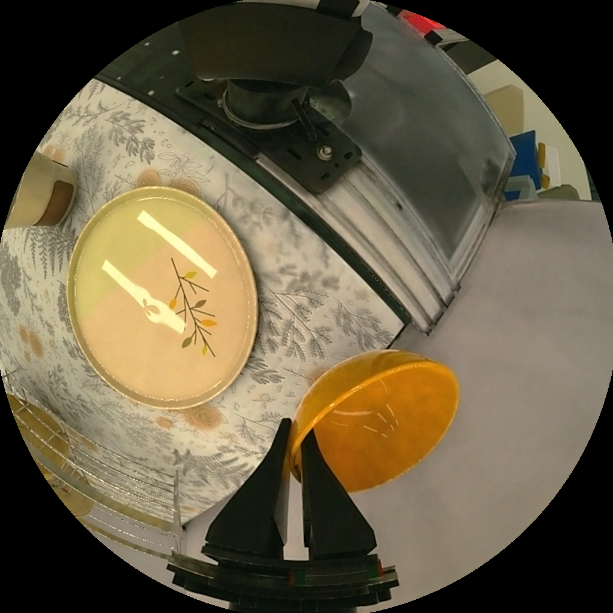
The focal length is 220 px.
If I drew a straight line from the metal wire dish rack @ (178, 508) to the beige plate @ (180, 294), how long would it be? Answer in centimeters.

27.3 cm

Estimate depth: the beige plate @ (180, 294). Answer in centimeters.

16.0 cm

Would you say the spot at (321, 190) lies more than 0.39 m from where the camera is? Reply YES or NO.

NO

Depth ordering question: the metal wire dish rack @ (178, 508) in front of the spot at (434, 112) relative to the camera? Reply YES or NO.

YES

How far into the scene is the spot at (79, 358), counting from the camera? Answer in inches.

5.8 in

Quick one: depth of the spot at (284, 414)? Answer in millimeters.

222 mm

